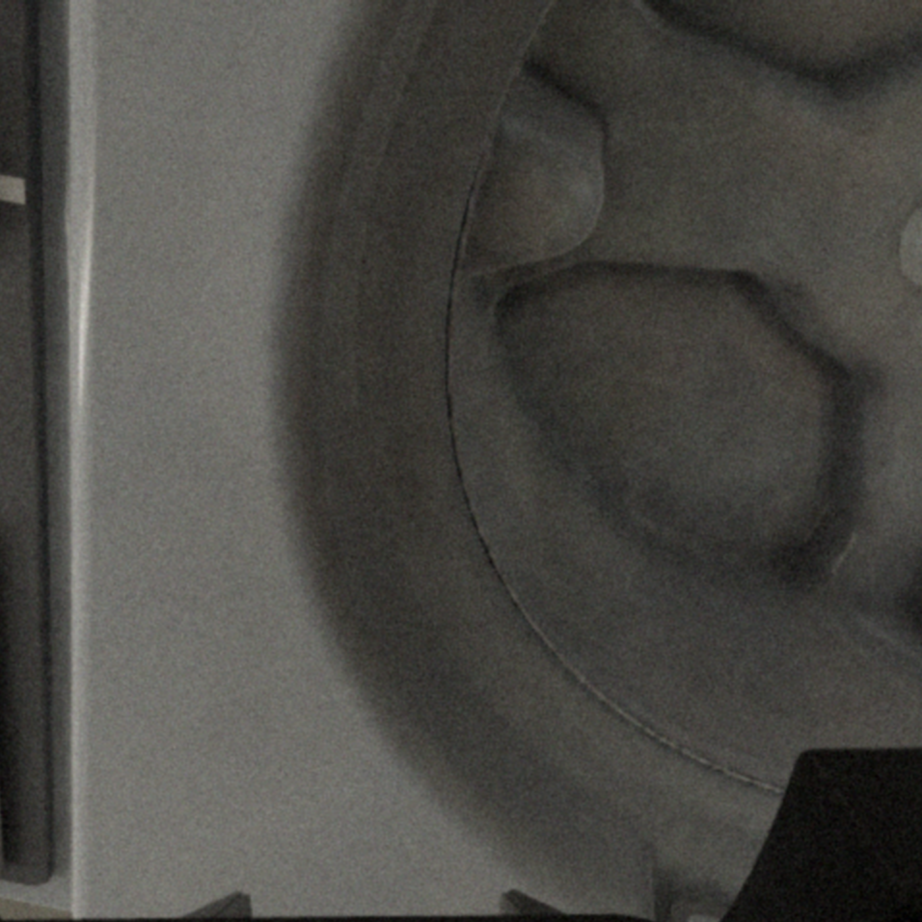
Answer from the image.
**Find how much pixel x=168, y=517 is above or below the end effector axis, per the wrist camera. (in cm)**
up by 5.7 centimeters

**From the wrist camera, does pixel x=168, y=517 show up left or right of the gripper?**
left

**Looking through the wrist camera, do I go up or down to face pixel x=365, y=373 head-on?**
up

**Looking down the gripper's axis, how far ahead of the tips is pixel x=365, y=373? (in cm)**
approx. 4.7 centimeters

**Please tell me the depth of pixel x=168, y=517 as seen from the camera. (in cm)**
approx. 15.2 centimeters

